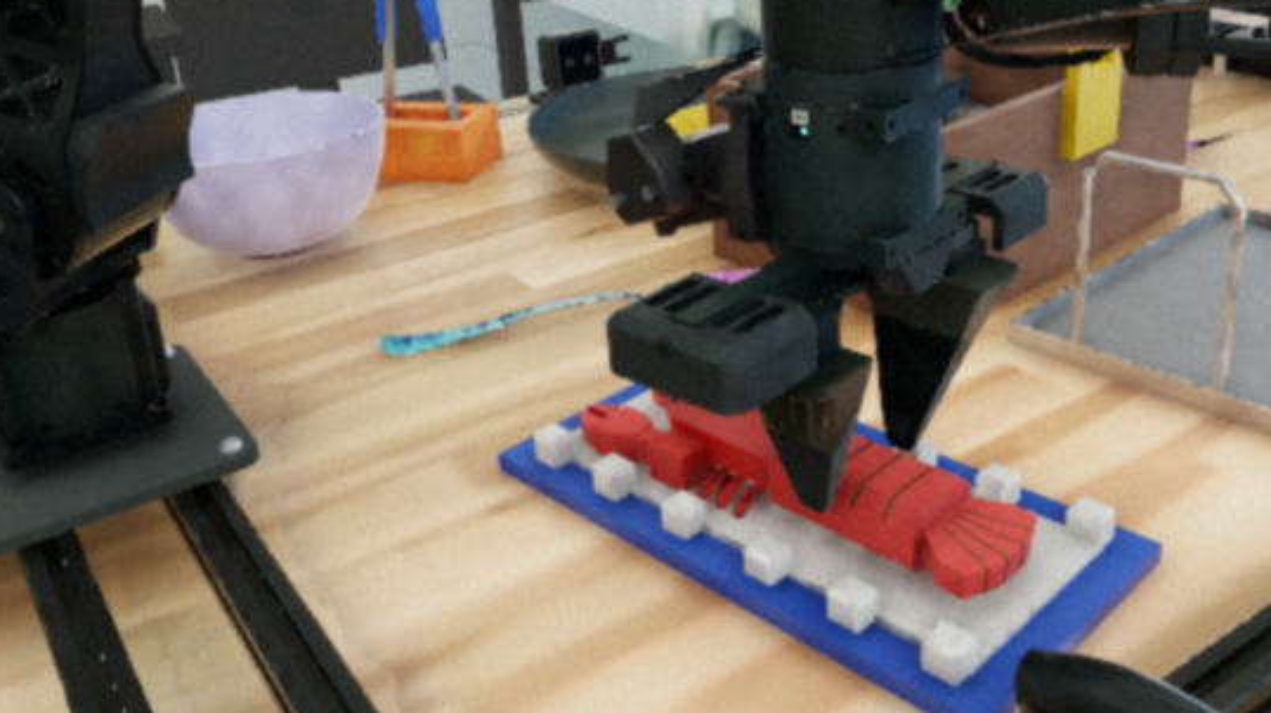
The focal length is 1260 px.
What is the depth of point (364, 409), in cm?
58.5
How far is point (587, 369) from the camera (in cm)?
60.9
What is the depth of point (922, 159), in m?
0.390
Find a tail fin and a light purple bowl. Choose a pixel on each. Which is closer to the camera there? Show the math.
Tail fin: pixel (950, 555), depth ≈ 41.0 cm
Light purple bowl: pixel (251, 157), depth ≈ 83.1 cm
Compare the depths: 41.0 < 83.1
Closer to the camera: tail fin
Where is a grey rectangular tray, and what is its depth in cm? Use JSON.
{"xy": [1177, 298], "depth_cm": 63.6}
